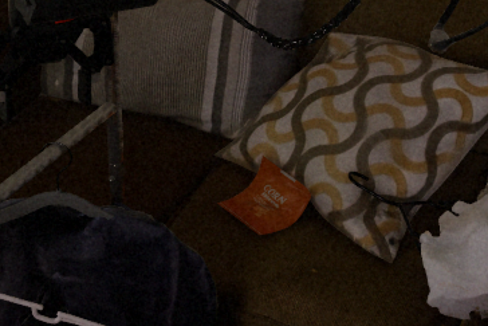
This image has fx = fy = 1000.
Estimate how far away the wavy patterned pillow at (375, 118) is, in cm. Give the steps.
Actual size ~ 36.9 cm
Edges: (307, 64), (449, 177)
Size in pixels = sqrt((449 - 307)**2 + (177 - 64)**2) = 181 px
Depth = focal length * actual size / size in pixels = 1000 * 36.9 / 181 = 203.9 cm
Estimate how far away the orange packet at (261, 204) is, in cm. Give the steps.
Actual size ~ 12.7 cm
Edges: (246, 225), (286, 173)
Size in pixels = sqrt((286 - 246)**2 + (225 - 173)**2) = 66 px
Depth = focal length * actual size / size in pixels = 1000 * 12.7 / 66 = 192.4 cm
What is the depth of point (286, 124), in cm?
195.3
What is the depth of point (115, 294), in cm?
144.1
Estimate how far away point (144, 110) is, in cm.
224.8
